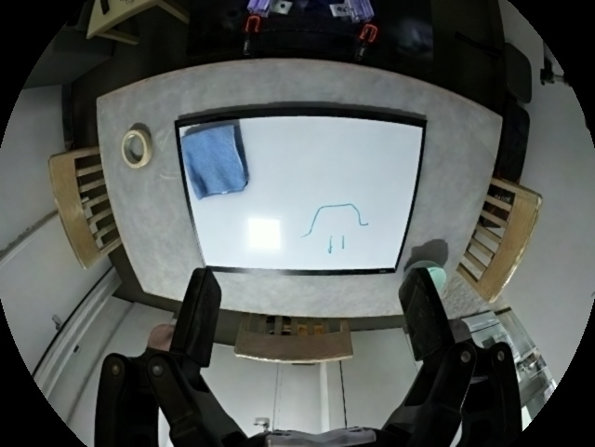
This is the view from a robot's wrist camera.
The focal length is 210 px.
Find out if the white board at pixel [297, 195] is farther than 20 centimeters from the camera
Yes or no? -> Yes
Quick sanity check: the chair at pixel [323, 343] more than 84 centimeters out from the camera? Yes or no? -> No
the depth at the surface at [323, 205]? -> Depth: 48.6 centimeters.
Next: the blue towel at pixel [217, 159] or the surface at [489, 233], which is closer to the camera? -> Closer: the blue towel at pixel [217, 159]
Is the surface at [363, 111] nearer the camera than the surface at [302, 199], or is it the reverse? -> The surface at [363, 111] is closest.
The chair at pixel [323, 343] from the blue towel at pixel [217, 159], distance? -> It's about 67.4 centimeters.
